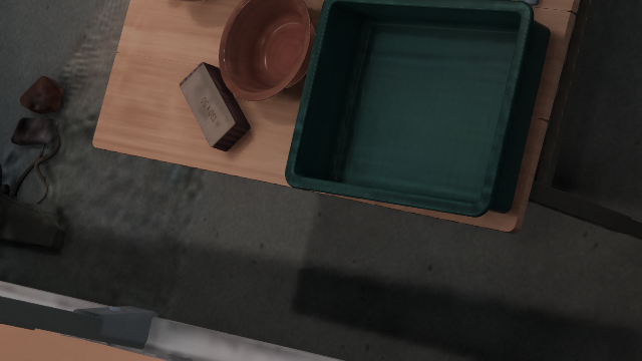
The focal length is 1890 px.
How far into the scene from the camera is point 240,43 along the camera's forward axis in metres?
2.643

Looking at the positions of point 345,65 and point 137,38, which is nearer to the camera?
point 345,65

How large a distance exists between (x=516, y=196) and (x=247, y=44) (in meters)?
0.508

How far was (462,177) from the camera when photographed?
7.843ft

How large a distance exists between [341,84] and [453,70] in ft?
0.557

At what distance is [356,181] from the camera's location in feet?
8.204

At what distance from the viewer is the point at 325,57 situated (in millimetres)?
2498

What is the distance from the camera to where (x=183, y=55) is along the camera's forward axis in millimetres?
2765

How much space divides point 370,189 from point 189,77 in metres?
0.429

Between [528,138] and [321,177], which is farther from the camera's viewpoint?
[321,177]

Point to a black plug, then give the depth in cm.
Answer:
(33, 130), 358.7 cm

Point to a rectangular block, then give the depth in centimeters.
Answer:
[199, 91], 267.8 centimeters

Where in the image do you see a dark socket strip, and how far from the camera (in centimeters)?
[37,230], 352.2 centimeters

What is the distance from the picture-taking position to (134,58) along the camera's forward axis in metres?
2.830

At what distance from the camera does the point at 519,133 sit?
2318 mm

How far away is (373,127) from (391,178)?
8.0 centimetres

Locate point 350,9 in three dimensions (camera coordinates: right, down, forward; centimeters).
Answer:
(3.9, -22.7, 251.4)

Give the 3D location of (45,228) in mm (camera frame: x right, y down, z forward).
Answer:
(-510, 88, 3509)

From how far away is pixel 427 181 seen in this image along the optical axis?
2425mm

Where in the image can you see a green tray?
(457, 88)
